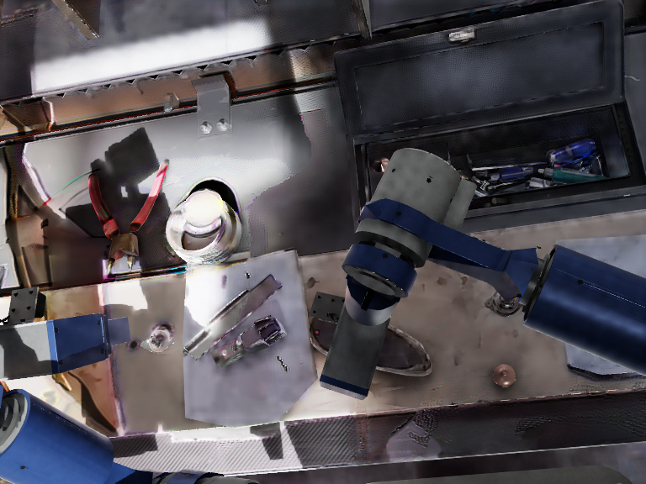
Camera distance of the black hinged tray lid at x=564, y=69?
85.0 cm.
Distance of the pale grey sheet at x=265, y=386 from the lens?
79.9 cm.
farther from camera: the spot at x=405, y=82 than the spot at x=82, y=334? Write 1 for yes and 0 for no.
1
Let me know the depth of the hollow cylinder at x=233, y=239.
87.7 cm.
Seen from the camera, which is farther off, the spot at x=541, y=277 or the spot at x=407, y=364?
The spot at x=407, y=364.
